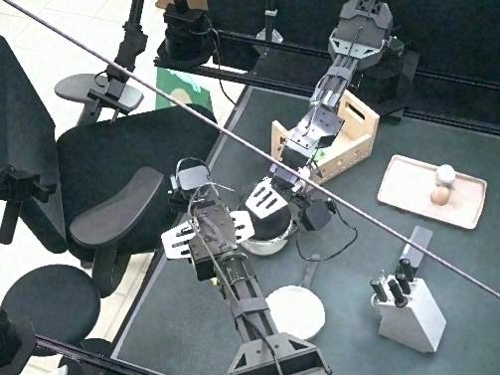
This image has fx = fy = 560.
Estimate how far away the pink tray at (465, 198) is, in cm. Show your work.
True span: about 22.4 cm
Opposite edges: (383, 177), (482, 206)
Span in the image = sqrt((482 - 383)^2 + (206 - 177)^2) = 103 px
Depth = focal length * true span / span in the image = 560 * 22.4 / 103 = 121.8 cm
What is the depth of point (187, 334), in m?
1.096
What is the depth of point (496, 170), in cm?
130.3
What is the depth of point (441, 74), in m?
1.476
